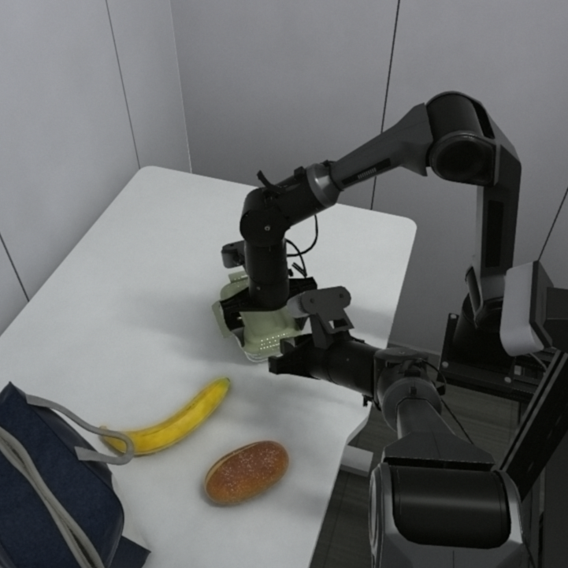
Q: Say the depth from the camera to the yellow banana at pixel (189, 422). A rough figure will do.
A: The distance between the camera and the yellow banana at pixel (189, 422) comes out to 0.86m.
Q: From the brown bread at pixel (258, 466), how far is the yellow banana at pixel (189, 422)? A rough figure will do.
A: The brown bread at pixel (258, 466) and the yellow banana at pixel (189, 422) sit about 0.13m from each other.
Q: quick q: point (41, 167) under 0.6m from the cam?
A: nope
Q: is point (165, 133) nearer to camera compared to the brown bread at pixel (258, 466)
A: nope
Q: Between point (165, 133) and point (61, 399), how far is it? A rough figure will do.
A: Straight-line distance, point (61, 399) to point (165, 133): 0.76m.
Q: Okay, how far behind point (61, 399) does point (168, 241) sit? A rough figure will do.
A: Behind point (61, 399), at a greater camera distance, sits point (168, 241), by 0.25m.
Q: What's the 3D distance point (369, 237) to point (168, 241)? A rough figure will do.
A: Going straight from point (369, 237) to point (168, 241) covers 0.39m.
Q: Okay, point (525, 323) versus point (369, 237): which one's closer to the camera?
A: Looking at point (525, 323) and point (369, 237), what sits nearer the lens is point (525, 323).
